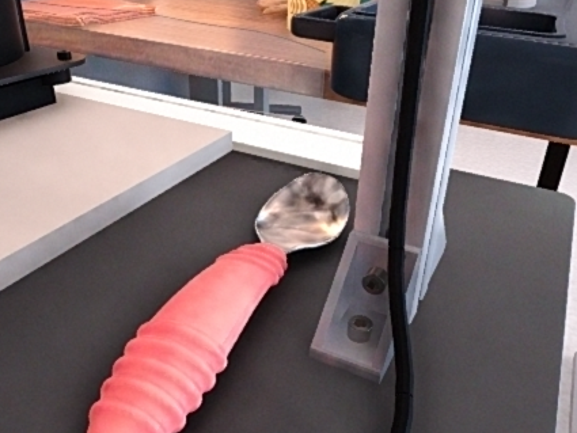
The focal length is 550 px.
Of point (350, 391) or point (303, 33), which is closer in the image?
point (350, 391)

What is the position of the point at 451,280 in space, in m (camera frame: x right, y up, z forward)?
(0.052, -0.020, 0.177)

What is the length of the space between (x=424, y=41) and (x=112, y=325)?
10.8 cm

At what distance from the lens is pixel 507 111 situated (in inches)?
11.23

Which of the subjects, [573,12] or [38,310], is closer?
[38,310]

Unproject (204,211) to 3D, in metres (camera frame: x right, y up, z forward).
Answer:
(-0.032, 0.002, 0.210)

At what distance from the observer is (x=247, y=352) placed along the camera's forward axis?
145mm

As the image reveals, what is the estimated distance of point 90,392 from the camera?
13.1 cm

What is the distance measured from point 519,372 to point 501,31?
204mm

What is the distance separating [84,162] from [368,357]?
142 mm

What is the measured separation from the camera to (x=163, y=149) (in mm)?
235

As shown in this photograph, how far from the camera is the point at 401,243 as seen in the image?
0.439ft

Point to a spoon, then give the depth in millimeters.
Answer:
(174, 338), 125 millimeters

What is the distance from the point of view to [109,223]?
19.8cm

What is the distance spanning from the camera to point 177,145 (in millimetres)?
240

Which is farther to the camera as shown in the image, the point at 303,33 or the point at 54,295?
the point at 303,33

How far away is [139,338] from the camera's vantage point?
0.414 ft

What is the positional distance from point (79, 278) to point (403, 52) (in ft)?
0.377
